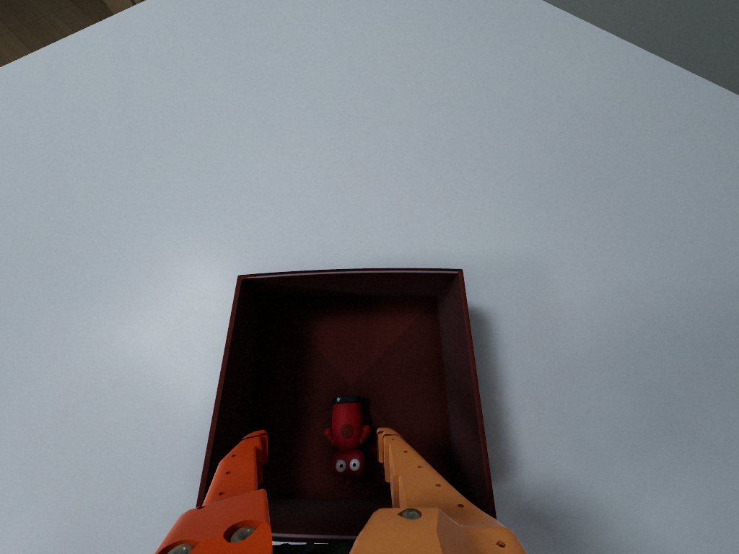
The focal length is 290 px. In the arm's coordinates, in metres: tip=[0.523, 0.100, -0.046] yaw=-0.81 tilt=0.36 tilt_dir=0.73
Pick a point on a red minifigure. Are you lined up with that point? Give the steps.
Red minifigure: pixel (348, 427)
Where the gripper would land: (350, 425)
Offset right in the image: about -0.001 m
Offset up in the image: about -0.001 m
Image right, in the arm's axes = (cos(yaw), sin(yaw)) = (cos(-0.81), sin(-0.81)) = (0.689, -0.724)
Image up, in the arm's axes = (-sin(yaw), cos(yaw)) = (0.724, 0.689)
Move = offset right * image right + offset up * image up = -0.001 * (0.689, -0.724) + (-0.001) * (0.724, 0.689) = (-0.001, 0.000) m
Goal = tip + move = (0.523, 0.100) + (-0.001, 0.000) = (0.522, 0.100) m
Distance to move = sqrt((-0.001)^2 + 0.000^2) = 0.001 m
Lined up (within 0.02 m)? 0.001 < 0.02, so yes
